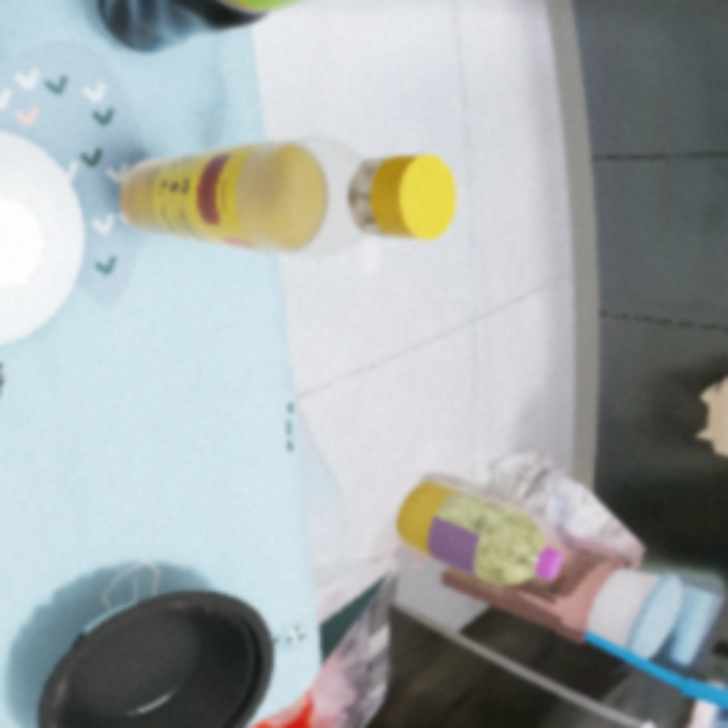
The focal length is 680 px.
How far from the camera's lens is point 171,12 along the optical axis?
25.5 cm

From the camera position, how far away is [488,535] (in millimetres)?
1153

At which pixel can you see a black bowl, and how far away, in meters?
[124,704], 0.406 meters

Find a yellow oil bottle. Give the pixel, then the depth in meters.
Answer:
[296,179], 0.224 meters

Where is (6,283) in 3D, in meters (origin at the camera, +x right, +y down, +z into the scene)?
(-0.155, -0.031, 0.265)

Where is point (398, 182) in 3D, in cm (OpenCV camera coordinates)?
(1.1, -5.4, 19.9)

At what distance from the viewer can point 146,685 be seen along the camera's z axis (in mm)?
415

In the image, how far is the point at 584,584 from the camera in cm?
121.1

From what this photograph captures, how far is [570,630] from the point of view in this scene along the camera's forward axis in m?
1.217

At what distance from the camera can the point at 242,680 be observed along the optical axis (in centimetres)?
42.9

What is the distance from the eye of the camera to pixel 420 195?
0.203m

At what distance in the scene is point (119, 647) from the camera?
0.394 metres
